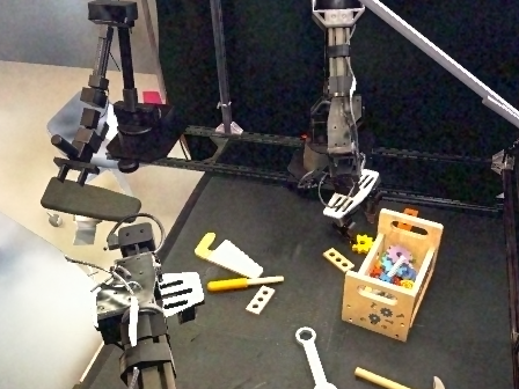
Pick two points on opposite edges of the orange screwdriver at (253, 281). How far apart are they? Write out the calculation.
Physical size ≈ 15.8 cm
Edges: (207, 287), (283, 278)
Size in pixels = √((283 − 207)² + (287 − 278)²) = 77 px
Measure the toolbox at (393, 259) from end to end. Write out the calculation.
Physical size ≈ 24.0 cm
Edges: (369, 329), (410, 215)
Size in pixels = √((410 − 369)² + (329 − 215)²) = 121 px
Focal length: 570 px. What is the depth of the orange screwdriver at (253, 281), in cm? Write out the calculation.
Distance from the camera = focal length × physical size / size in pixels = 570 × 15.8 / 77 = 117.0 cm
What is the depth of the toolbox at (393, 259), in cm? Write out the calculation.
Distance from the camera = focal length × physical size / size in pixels = 570 × 24.0 / 121 = 113.1 cm
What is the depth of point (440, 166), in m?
1.467
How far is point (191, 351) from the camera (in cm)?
105.9
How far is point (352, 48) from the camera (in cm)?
143.2
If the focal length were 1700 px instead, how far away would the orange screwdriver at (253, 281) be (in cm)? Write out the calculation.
Distance from the camera = focal length × physical size / size in pixels = 1700 × 15.8 / 77 = 348.8 cm
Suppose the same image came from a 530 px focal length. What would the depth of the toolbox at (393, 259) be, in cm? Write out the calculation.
Distance from the camera = focal length × physical size / size in pixels = 530 × 24.0 / 121 = 105.1 cm
